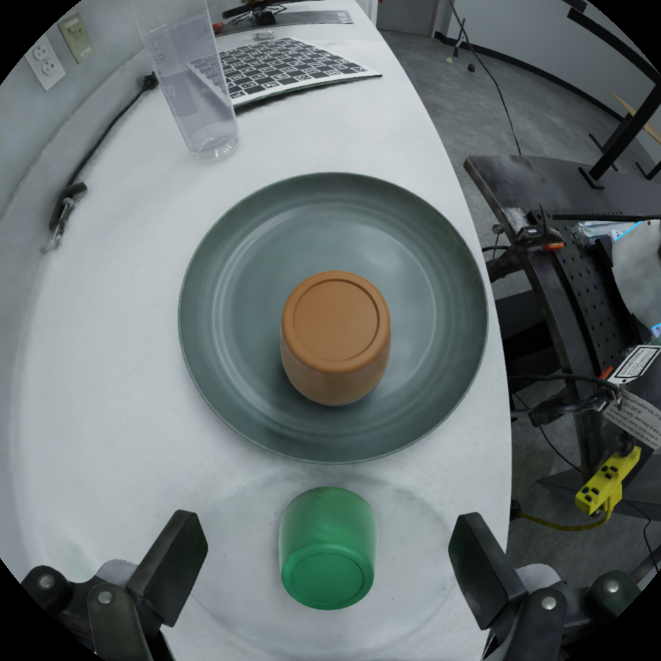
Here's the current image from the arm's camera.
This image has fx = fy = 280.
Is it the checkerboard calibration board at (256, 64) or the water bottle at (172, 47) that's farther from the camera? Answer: the checkerboard calibration board
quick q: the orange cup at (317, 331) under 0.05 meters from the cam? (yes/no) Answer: no
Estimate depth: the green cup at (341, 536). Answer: 0.128 meters
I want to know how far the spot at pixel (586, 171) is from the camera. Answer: 0.358 meters
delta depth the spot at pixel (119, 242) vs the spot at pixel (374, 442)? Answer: 0.077 meters
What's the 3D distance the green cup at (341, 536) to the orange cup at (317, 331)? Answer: 0.115 meters
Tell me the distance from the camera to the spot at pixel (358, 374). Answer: 0.131 meters
